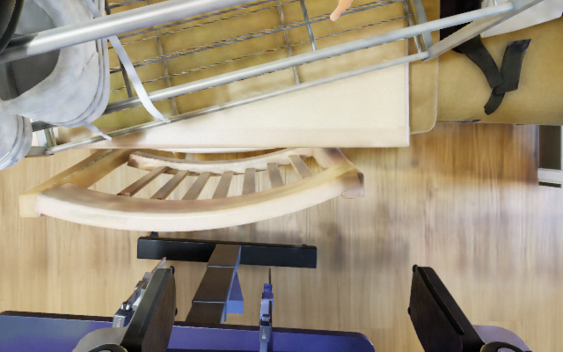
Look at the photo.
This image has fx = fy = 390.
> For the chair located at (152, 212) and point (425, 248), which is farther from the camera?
point (425, 248)
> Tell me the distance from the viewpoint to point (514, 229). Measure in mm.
around 1416mm
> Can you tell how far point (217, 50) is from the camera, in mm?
around 587mm
